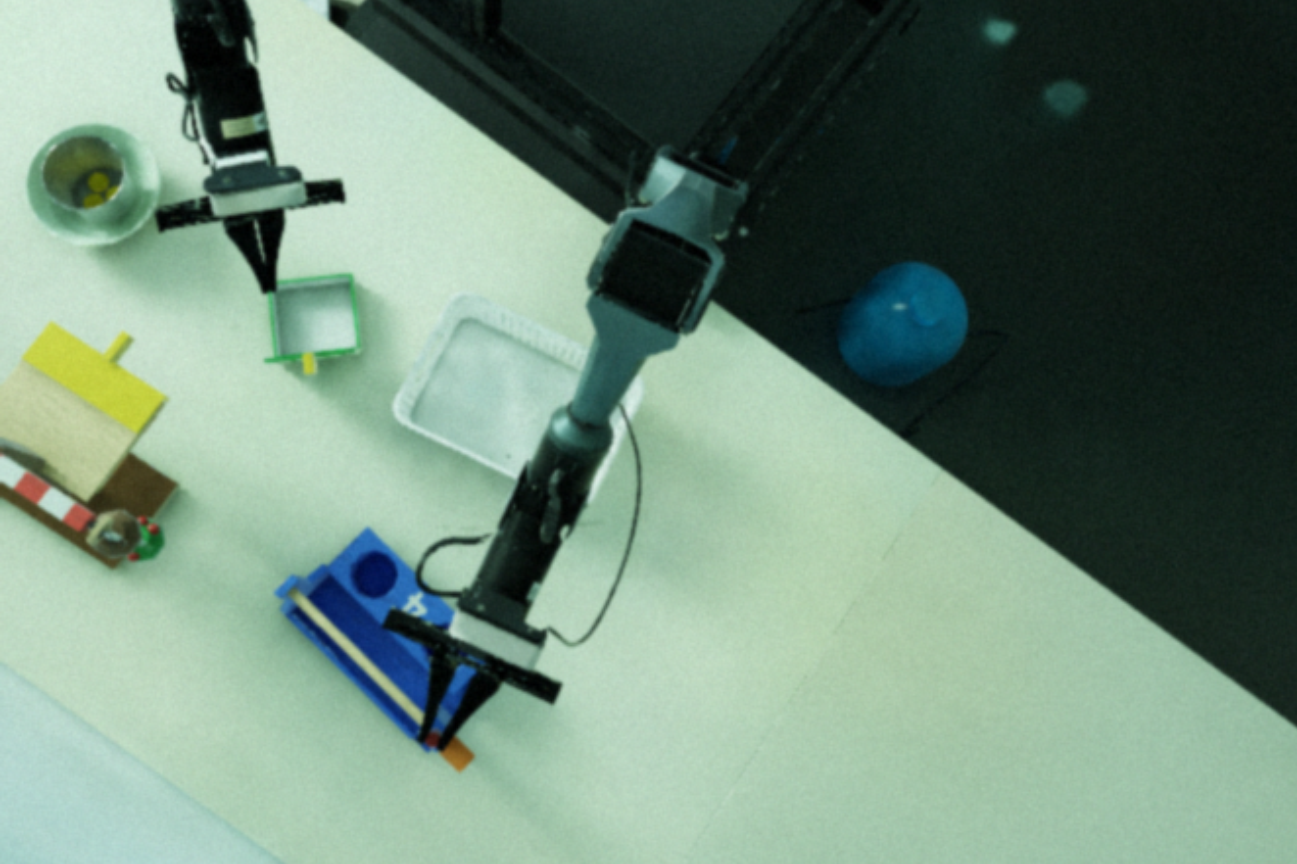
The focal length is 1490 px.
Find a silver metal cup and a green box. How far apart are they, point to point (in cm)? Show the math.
Silver metal cup: at (63, 161), depth ~ 147.4 cm
Green box: at (308, 322), depth ~ 153.7 cm
Difference across the image ~ 27.4 cm
Depth difference = 153.7 - 147.4 = 6.3 cm
Total distance = sqrt(difference across the image**2 + depth difference**2) = sqrt(27.4**2 + 6.3**2) = 28.1 cm
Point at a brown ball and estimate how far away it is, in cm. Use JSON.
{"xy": [118, 524], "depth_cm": 119.9}
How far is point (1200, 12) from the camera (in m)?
2.642
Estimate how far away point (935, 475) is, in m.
1.623
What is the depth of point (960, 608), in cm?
159.9
